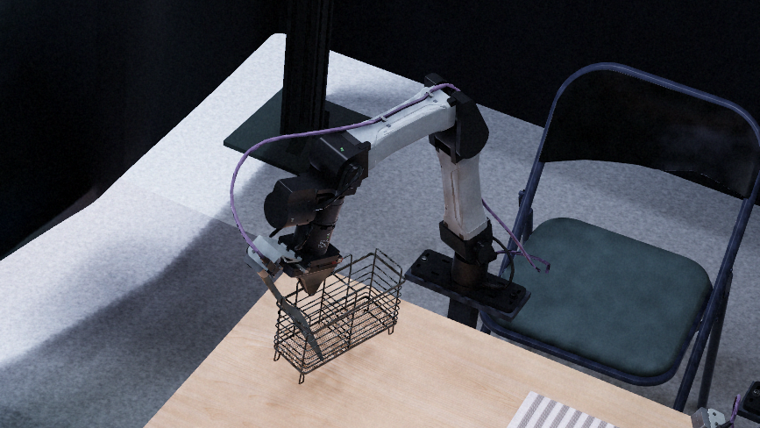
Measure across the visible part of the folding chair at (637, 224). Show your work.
True size: about 56.3 cm
Edges: (589, 369), (685, 85)
Size in the image = sqrt((685 - 589)^2 + (369 - 85)^2) = 300 px
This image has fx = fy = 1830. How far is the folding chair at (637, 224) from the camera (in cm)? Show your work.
Depth = focal length * true size / size in the image = 1830 * 56.3 / 300 = 343.4 cm
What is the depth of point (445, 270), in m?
3.235
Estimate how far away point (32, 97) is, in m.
3.720
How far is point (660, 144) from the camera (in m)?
3.489
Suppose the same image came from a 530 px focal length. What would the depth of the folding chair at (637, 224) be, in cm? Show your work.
Depth = focal length * true size / size in the image = 530 * 56.3 / 300 = 99.5 cm
